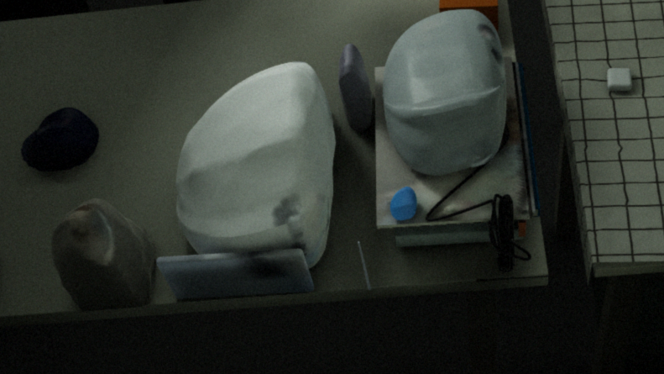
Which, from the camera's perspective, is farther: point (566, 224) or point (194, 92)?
point (566, 224)

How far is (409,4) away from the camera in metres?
1.671

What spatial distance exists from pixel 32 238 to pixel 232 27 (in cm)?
49.2

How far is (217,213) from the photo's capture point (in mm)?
1328

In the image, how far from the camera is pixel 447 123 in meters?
1.317

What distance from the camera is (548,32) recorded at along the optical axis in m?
1.628

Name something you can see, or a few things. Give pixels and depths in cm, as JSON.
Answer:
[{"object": "white bag", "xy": [239, 179], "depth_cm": 131.5}, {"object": "purplish-grey oval slab", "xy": [348, 81], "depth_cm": 142.6}, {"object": "dark blue pouch", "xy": [68, 143], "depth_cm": 155.0}, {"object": "bulging bag", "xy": [421, 106], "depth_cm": 132.6}, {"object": "black bundled cable", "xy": [504, 231], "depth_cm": 132.1}, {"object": "blue-grey rectangular slab", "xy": [249, 269], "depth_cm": 133.3}]

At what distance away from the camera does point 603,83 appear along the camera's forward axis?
1.519 meters

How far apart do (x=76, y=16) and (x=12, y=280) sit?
1.753 ft

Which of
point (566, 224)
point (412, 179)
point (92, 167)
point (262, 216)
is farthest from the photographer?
point (566, 224)

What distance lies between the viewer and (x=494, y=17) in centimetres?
155.6

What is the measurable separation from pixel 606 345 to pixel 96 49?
1.012 meters

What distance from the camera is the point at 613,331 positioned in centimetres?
161.9

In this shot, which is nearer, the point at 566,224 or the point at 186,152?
the point at 186,152

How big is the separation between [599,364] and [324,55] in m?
0.726

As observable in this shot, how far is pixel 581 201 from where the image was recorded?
1420 mm

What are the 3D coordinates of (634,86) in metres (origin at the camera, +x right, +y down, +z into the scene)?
(0.466, -0.154, 1.507)

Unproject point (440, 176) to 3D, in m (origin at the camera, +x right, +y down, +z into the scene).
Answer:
(0.152, -0.015, 1.380)
